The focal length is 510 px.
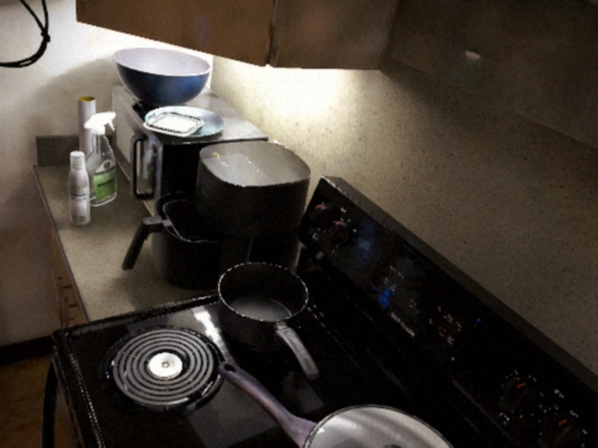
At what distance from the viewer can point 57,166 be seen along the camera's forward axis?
171.9cm

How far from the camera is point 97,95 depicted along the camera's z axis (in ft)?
5.54

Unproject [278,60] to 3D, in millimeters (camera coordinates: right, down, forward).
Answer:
(-39, -315, 982)

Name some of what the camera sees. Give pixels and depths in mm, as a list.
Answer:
- frying pan (292, 426): 852 mm
- dark blue bowl (186, 78): 1470 mm
- black air fryer (229, 193): 1195 mm
- dark grey saucepan (257, 302): 1191 mm

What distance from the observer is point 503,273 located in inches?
36.97

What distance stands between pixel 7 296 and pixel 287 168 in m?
1.28

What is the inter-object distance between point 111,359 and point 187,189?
0.59 meters

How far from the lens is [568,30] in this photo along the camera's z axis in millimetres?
783

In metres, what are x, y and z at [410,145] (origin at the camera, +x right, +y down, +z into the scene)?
(0.237, -0.167, 1.089)

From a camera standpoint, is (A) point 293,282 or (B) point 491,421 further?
(A) point 293,282

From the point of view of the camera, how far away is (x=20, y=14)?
1.46m

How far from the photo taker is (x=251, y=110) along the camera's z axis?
1.64m

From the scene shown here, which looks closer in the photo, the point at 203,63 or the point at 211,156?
the point at 211,156

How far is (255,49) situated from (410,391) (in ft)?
2.39

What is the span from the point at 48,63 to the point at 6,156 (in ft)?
1.09

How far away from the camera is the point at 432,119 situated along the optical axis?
3.374ft

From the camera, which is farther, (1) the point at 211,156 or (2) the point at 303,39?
(1) the point at 211,156

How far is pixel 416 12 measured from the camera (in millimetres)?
1025
